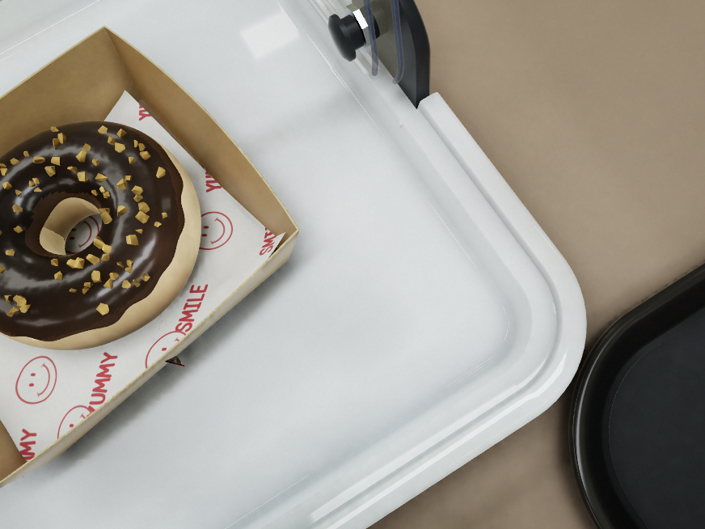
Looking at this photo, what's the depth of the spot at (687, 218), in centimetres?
19.9 centimetres
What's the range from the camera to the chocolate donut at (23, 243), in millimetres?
196 millimetres
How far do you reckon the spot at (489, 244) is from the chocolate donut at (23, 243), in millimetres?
178 millimetres
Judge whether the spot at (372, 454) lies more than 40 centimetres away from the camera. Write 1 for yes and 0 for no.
0
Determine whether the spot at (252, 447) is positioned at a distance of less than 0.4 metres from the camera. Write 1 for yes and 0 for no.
1
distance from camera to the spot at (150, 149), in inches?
8.0 inches
